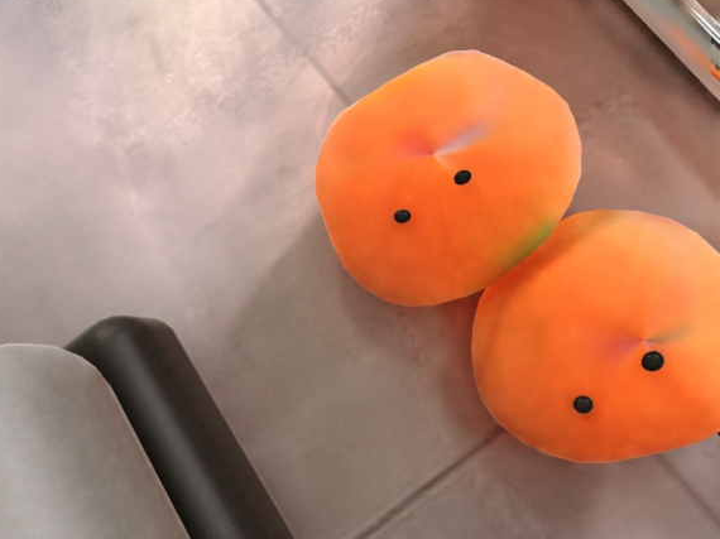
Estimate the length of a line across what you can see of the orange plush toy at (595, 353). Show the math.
Actual span ≈ 12.1 cm
Edges: (595, 209), (595, 462)
Span in pixels = 462 - 209 = 253 px
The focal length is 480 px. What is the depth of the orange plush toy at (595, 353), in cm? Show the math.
Distance = focal length × actual span / span in pixels = 480 × 12.1 / 253 = 23.0 cm
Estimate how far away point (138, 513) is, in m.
0.179
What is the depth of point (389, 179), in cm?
23.5
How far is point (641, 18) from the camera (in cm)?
31.4
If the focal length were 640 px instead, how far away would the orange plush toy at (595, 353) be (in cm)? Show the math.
Distance = focal length × actual span / span in pixels = 640 × 12.1 / 253 = 30.6 cm
